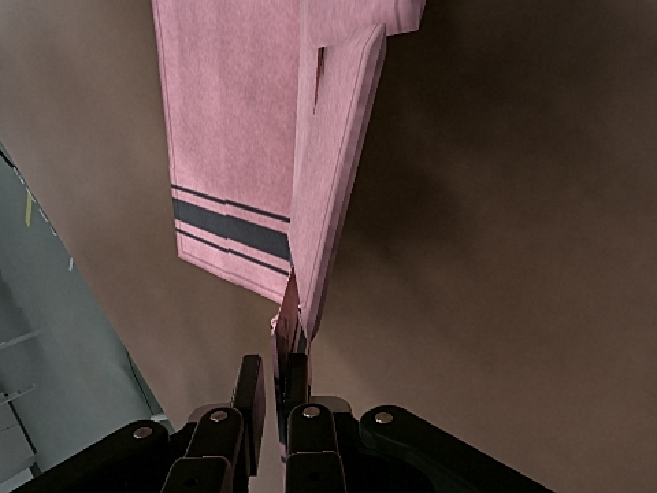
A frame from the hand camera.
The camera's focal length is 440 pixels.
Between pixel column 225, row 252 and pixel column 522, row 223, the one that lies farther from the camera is pixel column 225, row 252.
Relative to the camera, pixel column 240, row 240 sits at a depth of 0.315 m.
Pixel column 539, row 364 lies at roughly 0.211 m from the camera.
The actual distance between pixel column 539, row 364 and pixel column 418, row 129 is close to 0.123 m.
